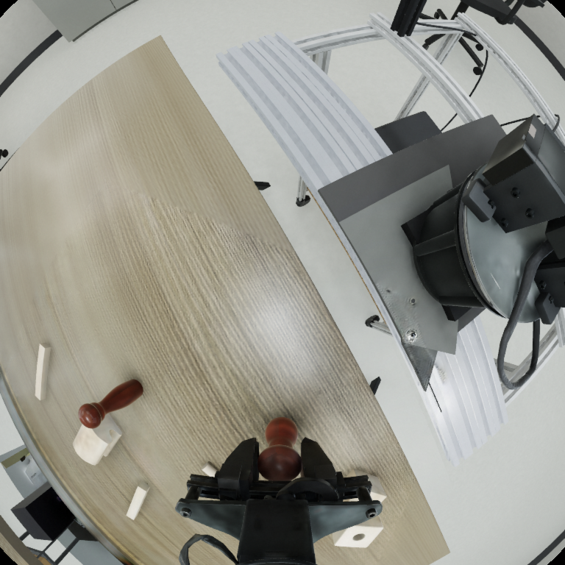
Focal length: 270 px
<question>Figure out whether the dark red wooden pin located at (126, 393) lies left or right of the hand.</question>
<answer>Left, I think.</answer>
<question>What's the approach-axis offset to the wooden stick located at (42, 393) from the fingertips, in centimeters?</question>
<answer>Approx. 3.4 cm.</answer>
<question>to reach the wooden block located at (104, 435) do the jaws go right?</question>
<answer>No.</answer>
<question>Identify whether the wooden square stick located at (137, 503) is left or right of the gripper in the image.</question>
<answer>My answer: left.</answer>
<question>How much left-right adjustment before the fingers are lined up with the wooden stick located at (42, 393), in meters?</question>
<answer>It comes to 0.262 m left.</answer>
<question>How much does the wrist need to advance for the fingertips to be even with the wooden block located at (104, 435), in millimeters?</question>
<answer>The wooden block located at (104, 435): 16 mm.</answer>
